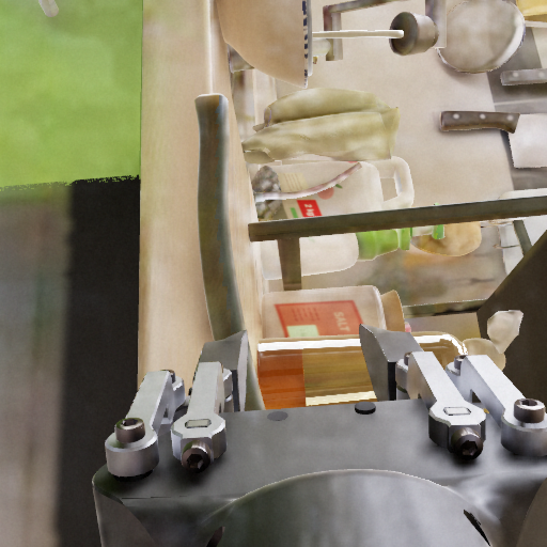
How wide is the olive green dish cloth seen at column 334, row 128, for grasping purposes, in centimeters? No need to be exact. 10
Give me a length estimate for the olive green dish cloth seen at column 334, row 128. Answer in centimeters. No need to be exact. 20
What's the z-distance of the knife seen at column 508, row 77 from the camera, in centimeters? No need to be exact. 102
